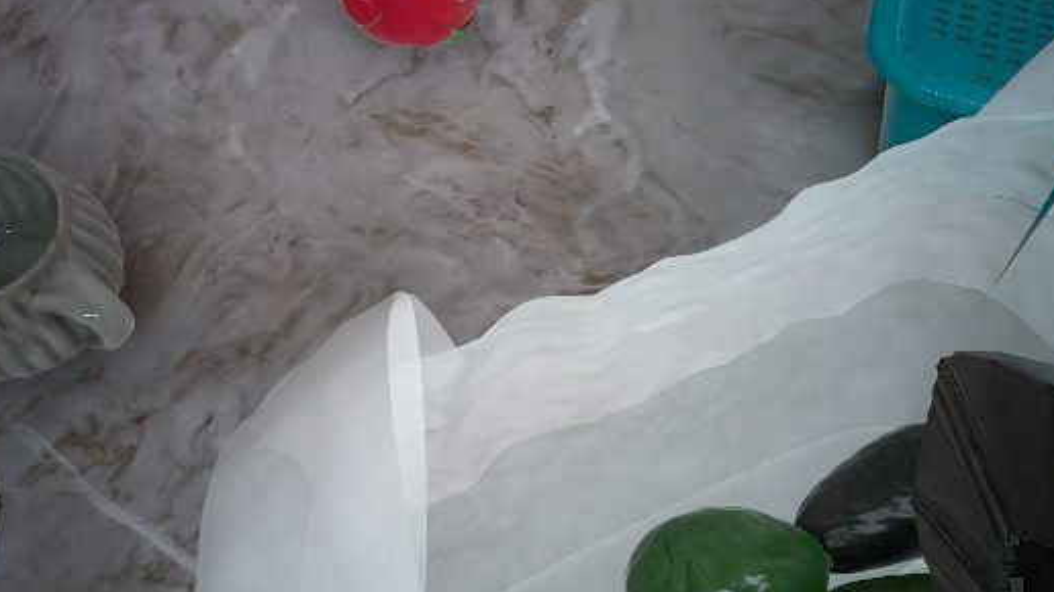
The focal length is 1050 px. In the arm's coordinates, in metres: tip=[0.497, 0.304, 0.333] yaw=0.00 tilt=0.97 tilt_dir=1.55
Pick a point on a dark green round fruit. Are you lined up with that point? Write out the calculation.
Dark green round fruit: at (740, 590)
Where the gripper would land if lowered straight down: below the picture
Gap right in the picture ≈ 0.098 m
Gap up in the picture ≈ 0.068 m
Picture right, in the arm's axes = (cos(yaw), sin(yaw)) = (cos(0.00), sin(0.00)) = (1.000, 0.000)
Picture up, in the arm's axes = (-sin(yaw), cos(yaw)) = (0.000, 1.000)
Move = gap right · picture right + gap up · picture up = 0.098 · (1.000, 0.000) + 0.068 · (0.000, 1.000) = (0.098, 0.068) m
Target = tip + move = (0.497, 0.304) + (0.098, 0.068) = (0.595, 0.372) m
Distance to move = √(0.098² + 0.068²) = 0.119 m
Lined up (within 0.02 m)? 0.119 ≥ 0.02, so no
